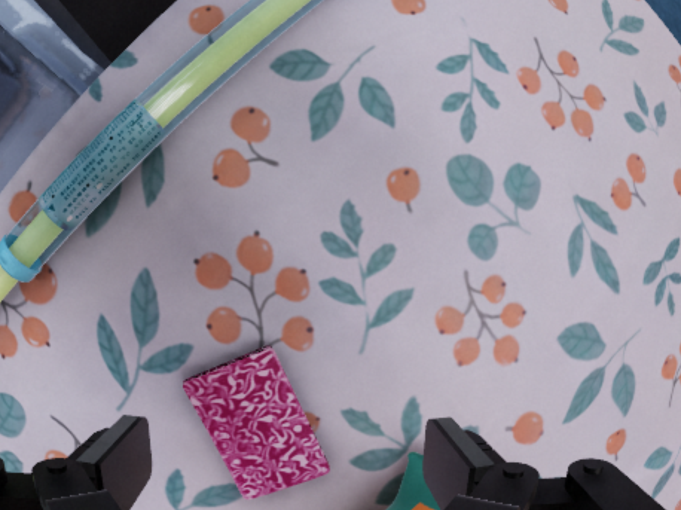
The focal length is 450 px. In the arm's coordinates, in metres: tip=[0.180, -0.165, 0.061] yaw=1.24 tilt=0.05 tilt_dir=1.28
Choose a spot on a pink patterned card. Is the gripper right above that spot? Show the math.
Pink patterned card: pixel (232, 400)
Spot straight below the gripper: (280, 353)
Offset right in the picture ≈ -0.027 m
Offset up in the picture ≈ -0.026 m
Picture right, in the arm's axes = (cos(yaw), sin(yaw)) = (cos(1.24), sin(1.24)) = (0.325, 0.946)
Picture up, in the arm's axes = (-sin(yaw), cos(yaw)) = (-0.946, 0.325)
Move = offset right × picture right + offset up × picture up = -0.027 × (0.325, 0.946) + (-0.026) × (-0.946, 0.325) = (0.016, -0.034) m
New position = tip + move = (0.180, -0.165) + (0.016, -0.034) = (0.196, -0.199) m
Distance to move = √(0.016² + (-0.034)²) = 0.038 m
Lined up (within 0.02 m)? 0.038 ≥ 0.02, so no
